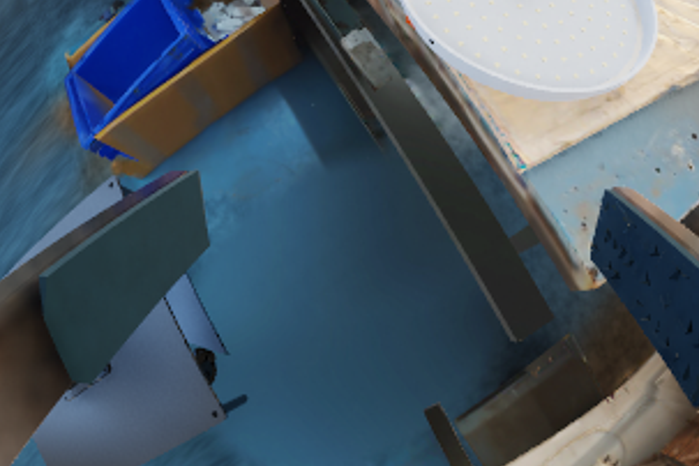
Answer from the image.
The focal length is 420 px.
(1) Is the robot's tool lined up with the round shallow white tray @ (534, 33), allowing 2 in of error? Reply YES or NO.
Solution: NO
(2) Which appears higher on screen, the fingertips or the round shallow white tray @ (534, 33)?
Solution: the round shallow white tray @ (534, 33)
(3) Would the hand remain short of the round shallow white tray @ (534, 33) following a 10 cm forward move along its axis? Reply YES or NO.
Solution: YES
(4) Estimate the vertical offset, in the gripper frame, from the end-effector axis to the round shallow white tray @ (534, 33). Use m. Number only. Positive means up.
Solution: +0.054
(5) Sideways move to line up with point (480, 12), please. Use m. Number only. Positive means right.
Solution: +0.046
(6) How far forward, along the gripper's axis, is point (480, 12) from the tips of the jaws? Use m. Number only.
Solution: 0.184
